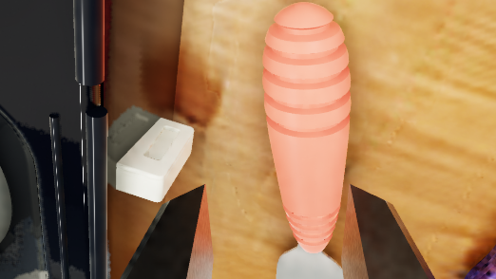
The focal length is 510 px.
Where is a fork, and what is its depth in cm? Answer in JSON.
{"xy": [303, 130], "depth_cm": 13.7}
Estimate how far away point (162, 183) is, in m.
0.140
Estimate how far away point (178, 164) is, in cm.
15.0
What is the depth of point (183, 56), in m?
0.156
